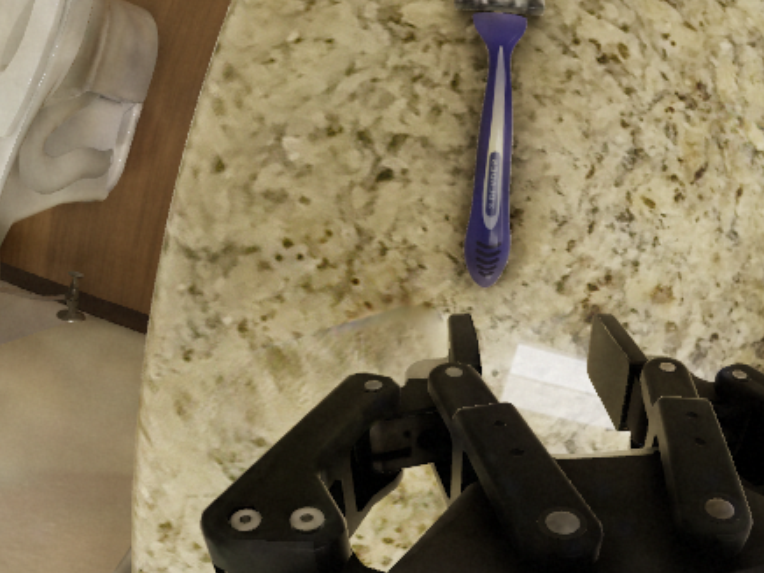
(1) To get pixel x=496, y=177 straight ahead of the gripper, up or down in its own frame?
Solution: up
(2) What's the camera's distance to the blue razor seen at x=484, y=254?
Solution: 213 mm
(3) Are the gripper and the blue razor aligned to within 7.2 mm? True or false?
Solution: false
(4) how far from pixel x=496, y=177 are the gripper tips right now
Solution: 68 mm
